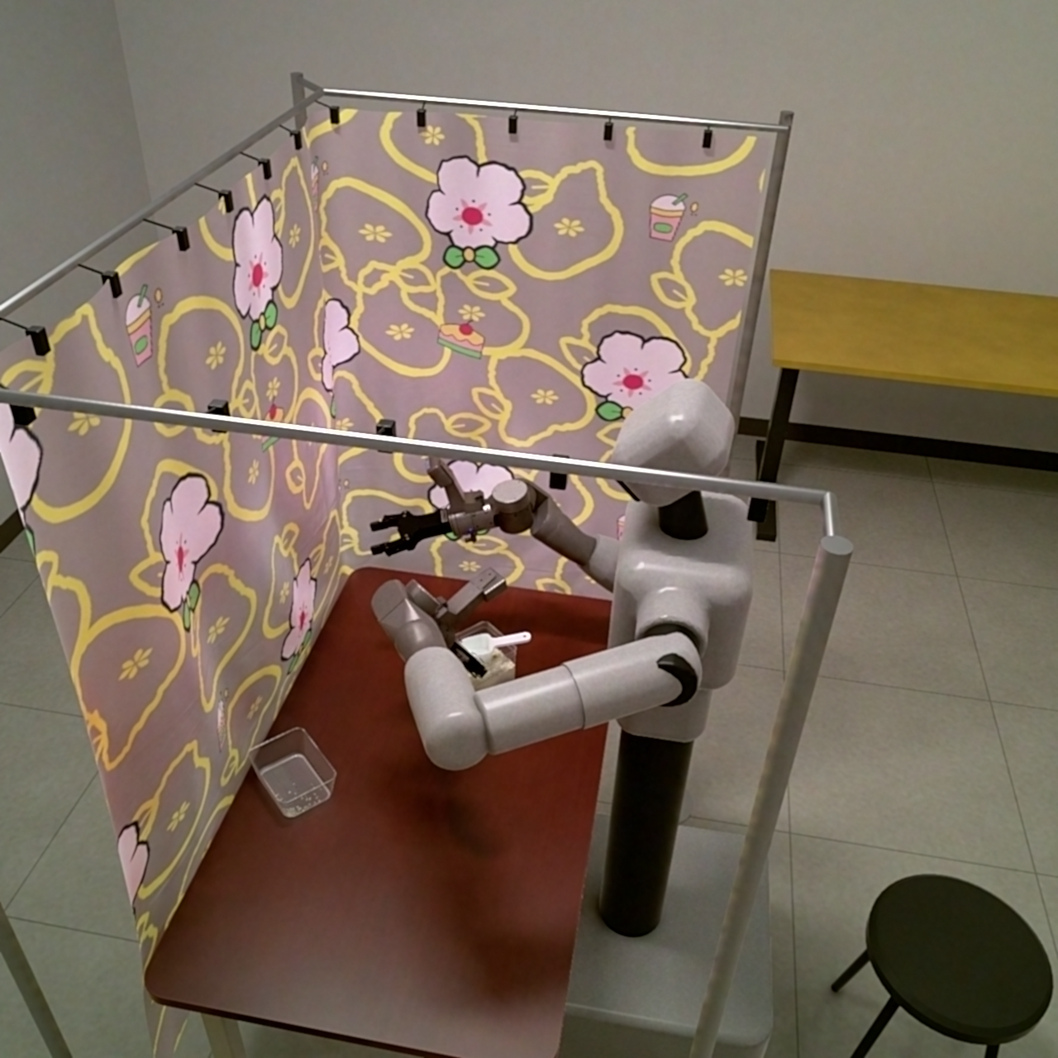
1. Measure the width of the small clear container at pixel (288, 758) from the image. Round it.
Somewhere near 0.1m.
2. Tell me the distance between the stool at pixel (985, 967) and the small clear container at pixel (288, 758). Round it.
approx 1.3m
